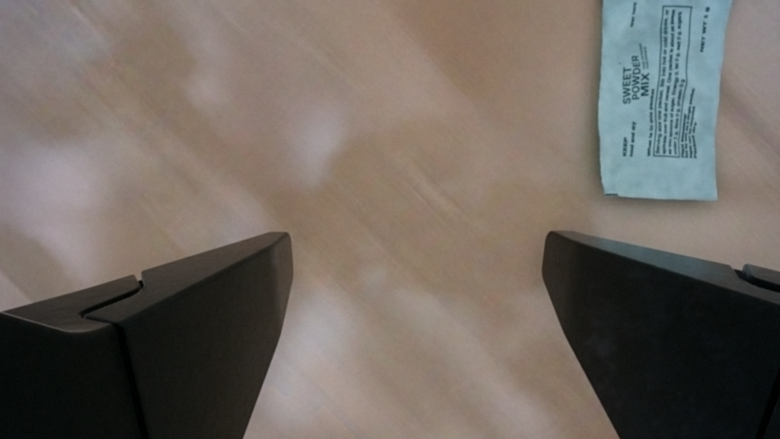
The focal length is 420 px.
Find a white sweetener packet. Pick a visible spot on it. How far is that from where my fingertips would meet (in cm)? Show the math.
Where the fingertips would meet: at (418, 255), depth ≈ 8.9 cm
White sweetener packet: at (647, 56), depth ≈ 11.3 cm
Ahead = object depth − fingertip depth = 11.3 − 8.9 = 2.4 cm
Right of the fingertips ≈ 6.3 cm
Down from the fingertips ≈ -5.1 cm
Total distance = √(ahead² + right² + down²) = √(2.4² + 6.3² + (-5.1)²) = 8.5 cm
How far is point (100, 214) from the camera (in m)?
0.130
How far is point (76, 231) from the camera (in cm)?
13.1
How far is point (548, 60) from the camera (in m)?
0.118
